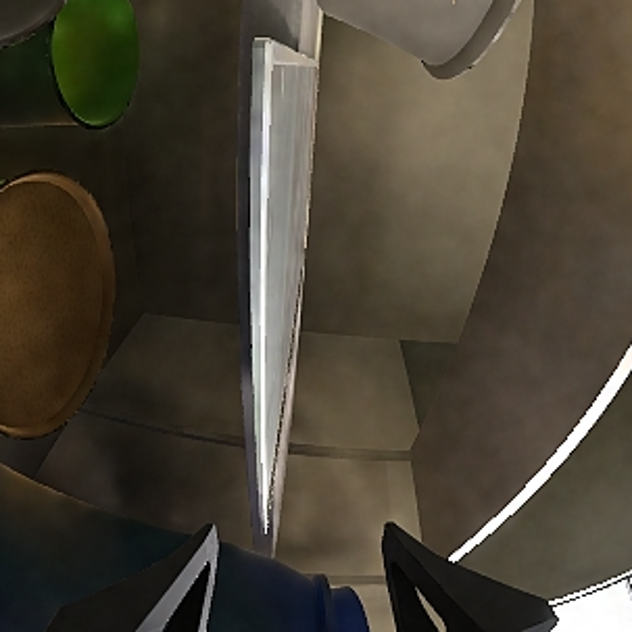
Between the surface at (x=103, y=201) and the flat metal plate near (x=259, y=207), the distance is 145.5 centimeters.
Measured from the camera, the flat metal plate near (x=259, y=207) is 9.6 centimeters away.
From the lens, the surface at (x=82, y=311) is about 77.8 centimeters away.
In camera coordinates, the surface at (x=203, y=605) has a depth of 9.4 centimeters.
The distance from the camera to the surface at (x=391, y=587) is 10.7 centimeters.
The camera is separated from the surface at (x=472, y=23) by 22.7 centimeters.
